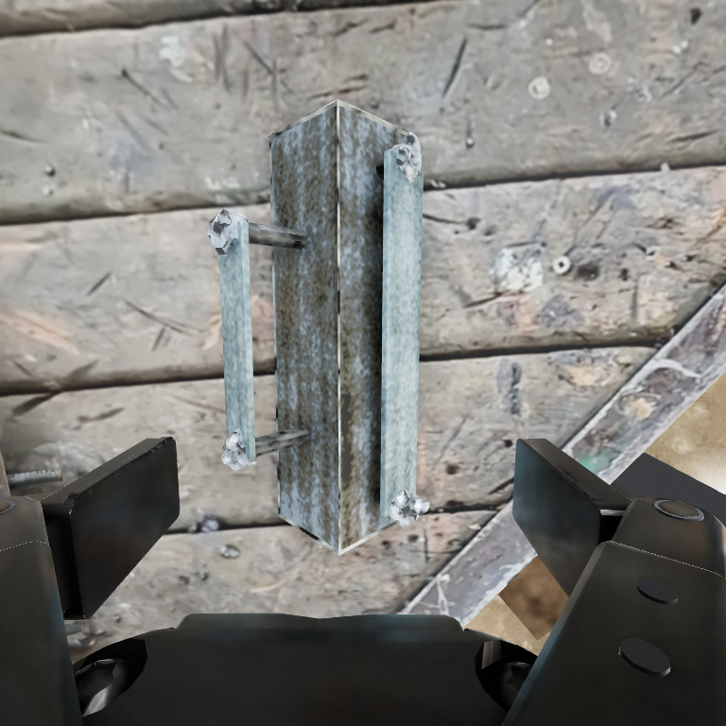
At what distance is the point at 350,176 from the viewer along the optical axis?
0.157m

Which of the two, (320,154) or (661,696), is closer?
(661,696)

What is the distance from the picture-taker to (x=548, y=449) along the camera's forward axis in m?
0.094

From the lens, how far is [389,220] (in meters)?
0.156

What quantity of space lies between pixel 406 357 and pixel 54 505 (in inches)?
4.97

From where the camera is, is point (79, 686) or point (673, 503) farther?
point (673, 503)

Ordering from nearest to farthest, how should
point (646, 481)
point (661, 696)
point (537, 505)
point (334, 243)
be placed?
point (661, 696)
point (537, 505)
point (334, 243)
point (646, 481)

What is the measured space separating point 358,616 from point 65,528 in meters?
0.053

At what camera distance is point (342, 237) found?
15.8 centimetres

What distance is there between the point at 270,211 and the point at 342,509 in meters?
0.134

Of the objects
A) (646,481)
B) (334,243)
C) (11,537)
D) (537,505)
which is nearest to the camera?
(11,537)

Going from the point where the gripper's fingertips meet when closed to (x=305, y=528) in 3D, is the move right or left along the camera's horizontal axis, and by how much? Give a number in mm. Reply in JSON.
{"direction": "left", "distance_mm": 22}

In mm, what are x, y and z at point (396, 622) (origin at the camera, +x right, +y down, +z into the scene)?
(4, 27, 43)

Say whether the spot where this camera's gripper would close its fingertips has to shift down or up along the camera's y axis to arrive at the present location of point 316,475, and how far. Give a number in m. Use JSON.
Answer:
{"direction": "down", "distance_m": 0.022}

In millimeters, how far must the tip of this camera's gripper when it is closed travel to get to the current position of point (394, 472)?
60

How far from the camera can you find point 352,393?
0.169 metres

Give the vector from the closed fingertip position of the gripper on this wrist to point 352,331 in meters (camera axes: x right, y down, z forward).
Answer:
(0.000, -0.040, 0.047)

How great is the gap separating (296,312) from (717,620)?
0.163 m

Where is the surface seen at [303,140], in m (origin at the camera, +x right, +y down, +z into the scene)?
(-0.024, -0.089, 0.165)

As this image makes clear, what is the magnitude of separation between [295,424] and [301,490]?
1.19 inches

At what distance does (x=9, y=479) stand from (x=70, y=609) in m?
0.178

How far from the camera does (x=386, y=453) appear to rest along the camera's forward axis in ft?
0.552

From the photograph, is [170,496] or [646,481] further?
[646,481]

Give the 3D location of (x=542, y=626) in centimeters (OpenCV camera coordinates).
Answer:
(39.4, 57.8, 90.9)

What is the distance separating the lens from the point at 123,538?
81mm

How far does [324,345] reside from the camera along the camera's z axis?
0.551ft

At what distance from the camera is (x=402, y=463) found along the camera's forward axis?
17.6 cm
